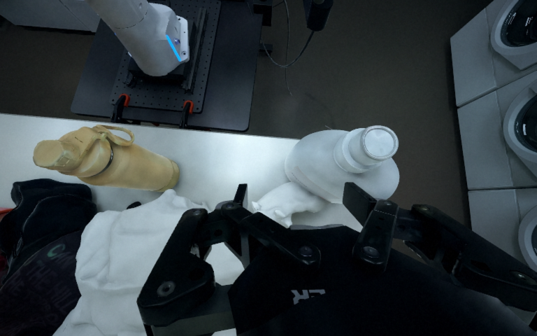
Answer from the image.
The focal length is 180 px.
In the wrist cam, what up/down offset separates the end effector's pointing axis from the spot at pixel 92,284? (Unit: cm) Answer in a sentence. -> Looking through the wrist camera, the vertical separation between the gripper's forward line and the spot at pixel 92,284 is 17.6 centimetres down.
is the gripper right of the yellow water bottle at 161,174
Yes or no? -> Yes
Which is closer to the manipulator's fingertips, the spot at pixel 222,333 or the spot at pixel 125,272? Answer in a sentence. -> When the spot at pixel 222,333 and the spot at pixel 125,272 are compared by distance to the fingertips, the closer is the spot at pixel 125,272.
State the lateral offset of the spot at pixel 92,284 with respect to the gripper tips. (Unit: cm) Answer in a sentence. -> Laterally, the spot at pixel 92,284 lies away from the gripper tips by 28.5 centimetres left.
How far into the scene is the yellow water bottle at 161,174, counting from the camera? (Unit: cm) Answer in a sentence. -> Along the camera's viewing axis, the yellow water bottle at 161,174 is 40.2 centimetres out.
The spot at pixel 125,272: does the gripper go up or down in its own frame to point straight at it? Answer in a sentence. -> To aim directly at the spot at pixel 125,272, the end effector must shift, in its own frame, down.
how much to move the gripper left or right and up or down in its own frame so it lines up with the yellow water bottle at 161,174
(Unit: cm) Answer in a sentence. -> The sideways and vertical offset from the gripper's axis to the yellow water bottle at 161,174 is 26.2 centimetres left and 6.7 centimetres down.
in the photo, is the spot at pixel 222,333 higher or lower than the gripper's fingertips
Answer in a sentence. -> The spot at pixel 222,333 is lower in the photo.
